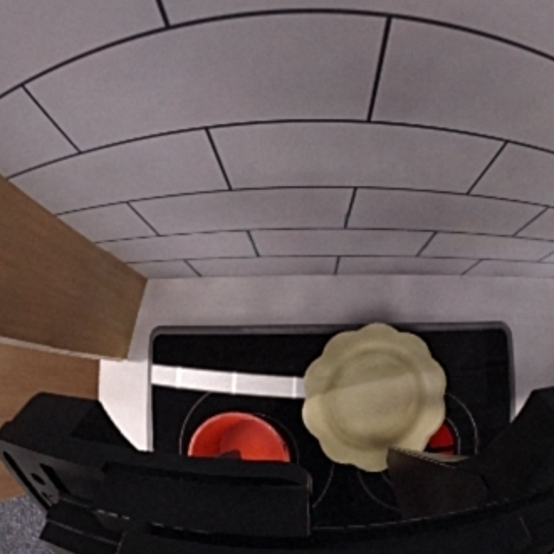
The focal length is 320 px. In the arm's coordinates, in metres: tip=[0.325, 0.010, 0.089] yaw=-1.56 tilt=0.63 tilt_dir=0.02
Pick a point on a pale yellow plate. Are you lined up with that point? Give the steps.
Pale yellow plate: at (383, 390)
Where the gripper would land, going straight down: (313, 438)
Error right in the image ≈ 0.046 m
Error up in the image ≈ 0.031 m
Image right, in the arm's axes = (cos(yaw), sin(yaw)) = (cos(-1.56), sin(-1.56)) = (0.011, -1.000)
Image up, in the arm's axes = (-sin(yaw), cos(yaw)) = (1.000, 0.011)
Move = error right × image right + error up × image up = 0.046 × (0.011, -1.000) + 0.031 × (1.000, 0.011) = (0.032, -0.046) m
Goal = tip + move = (0.325, 0.010) + (0.032, -0.046) = (0.357, -0.036) m
Length of the move = √(0.032² + (-0.046)²) = 0.056 m
Lined up (within 0.02 m)? 0.056 ≥ 0.02, so no
